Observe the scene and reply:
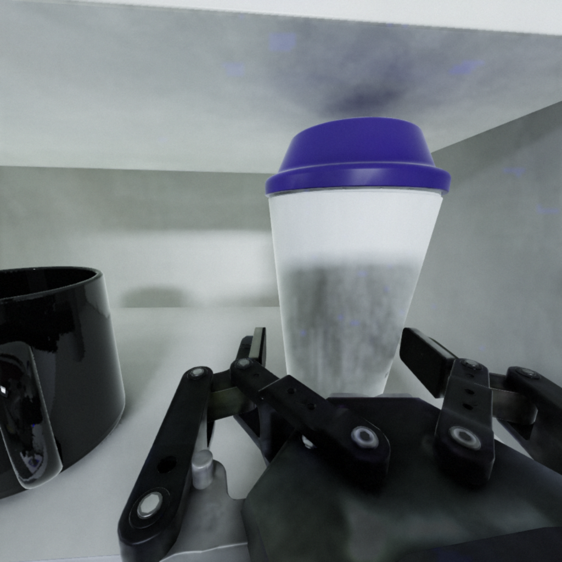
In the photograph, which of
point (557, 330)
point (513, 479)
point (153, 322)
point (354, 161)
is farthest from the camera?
point (153, 322)

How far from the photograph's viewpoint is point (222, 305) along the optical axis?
1.123 feet

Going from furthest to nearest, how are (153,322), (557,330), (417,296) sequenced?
(153,322), (417,296), (557,330)

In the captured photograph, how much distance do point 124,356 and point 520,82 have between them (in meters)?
0.309

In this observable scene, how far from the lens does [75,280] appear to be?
0.509 ft

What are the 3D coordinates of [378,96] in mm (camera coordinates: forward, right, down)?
(111, 45, -86)

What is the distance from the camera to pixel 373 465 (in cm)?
5.4

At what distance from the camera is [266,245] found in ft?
1.065

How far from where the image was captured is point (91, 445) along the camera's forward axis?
127 mm

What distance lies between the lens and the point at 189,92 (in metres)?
0.110

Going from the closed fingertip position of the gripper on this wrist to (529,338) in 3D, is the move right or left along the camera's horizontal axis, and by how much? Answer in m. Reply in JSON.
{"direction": "right", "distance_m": 0.098}

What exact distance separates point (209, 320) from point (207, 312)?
27 mm

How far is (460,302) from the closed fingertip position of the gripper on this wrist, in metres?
0.097

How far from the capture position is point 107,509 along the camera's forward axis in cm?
10.5

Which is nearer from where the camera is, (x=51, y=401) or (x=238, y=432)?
(x=51, y=401)

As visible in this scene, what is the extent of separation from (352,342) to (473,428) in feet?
0.185

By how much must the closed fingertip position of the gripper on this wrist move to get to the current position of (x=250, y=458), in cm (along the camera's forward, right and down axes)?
(-3.5, -4.9, 6.0)

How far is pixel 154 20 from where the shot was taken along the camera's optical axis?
70mm

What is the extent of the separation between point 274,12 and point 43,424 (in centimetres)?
15.2

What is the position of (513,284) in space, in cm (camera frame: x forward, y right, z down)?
(13.4, 13.0, 0.2)

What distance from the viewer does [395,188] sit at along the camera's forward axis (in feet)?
0.304

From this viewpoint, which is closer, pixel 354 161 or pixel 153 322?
pixel 354 161

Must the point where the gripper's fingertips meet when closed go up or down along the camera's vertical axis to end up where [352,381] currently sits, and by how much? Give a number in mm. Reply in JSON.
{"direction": "down", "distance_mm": 18}

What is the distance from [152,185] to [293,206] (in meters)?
0.267

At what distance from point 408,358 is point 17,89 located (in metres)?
0.240

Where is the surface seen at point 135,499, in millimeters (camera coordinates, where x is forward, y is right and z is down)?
(53, -32, 48)

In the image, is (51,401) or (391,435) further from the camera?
(51,401)
